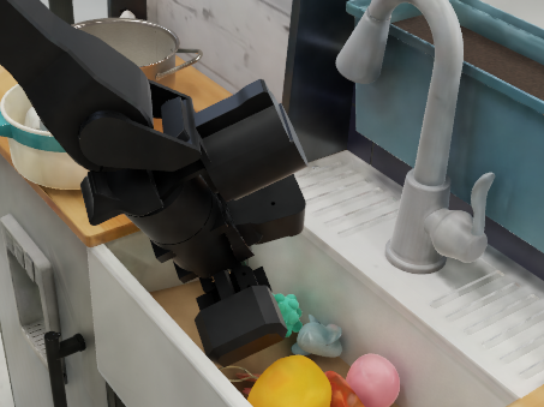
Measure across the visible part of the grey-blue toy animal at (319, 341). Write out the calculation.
Real size ≈ 4.0 cm
Endpoints: (299, 333), (342, 350)
Size in pixels = √((342 − 299)² + (350 − 333)²) = 46 px
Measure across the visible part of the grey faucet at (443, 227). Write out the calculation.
Real size ≈ 7.5 cm
Endpoints: (397, 214), (487, 241)
Size in pixels = √((487 − 397)² + (241 − 214)²) = 94 px
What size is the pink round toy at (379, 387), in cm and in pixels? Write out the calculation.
Real size ≈ 4.4 cm
Endpoints: (358, 358), (391, 404)
Size in pixels = √((391 − 358)² + (404 − 358)²) = 57 px
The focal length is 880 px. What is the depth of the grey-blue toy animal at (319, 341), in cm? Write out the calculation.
Distance from the camera = focal length × real size ÷ size in pixels = 880 × 4.0 ÷ 46 = 76.5 cm
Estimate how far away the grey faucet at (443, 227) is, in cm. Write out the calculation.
Distance from the camera = focal length × real size ÷ size in pixels = 880 × 7.5 ÷ 94 = 70.2 cm
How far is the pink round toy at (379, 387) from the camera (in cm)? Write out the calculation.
Distance from the camera = focal length × real size ÷ size in pixels = 880 × 4.4 ÷ 57 = 67.9 cm
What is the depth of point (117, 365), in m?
0.77
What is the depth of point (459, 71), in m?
0.61
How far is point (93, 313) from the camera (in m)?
0.78
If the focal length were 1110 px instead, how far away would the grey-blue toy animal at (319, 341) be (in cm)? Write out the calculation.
Distance from the camera = focal length × real size ÷ size in pixels = 1110 × 4.0 ÷ 46 = 96.5 cm
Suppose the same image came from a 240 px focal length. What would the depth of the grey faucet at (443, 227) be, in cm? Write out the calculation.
Distance from the camera = focal length × real size ÷ size in pixels = 240 × 7.5 ÷ 94 = 19.1 cm
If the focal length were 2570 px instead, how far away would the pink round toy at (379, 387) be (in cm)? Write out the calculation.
Distance from the camera = focal length × real size ÷ size in pixels = 2570 × 4.4 ÷ 57 = 198.4 cm
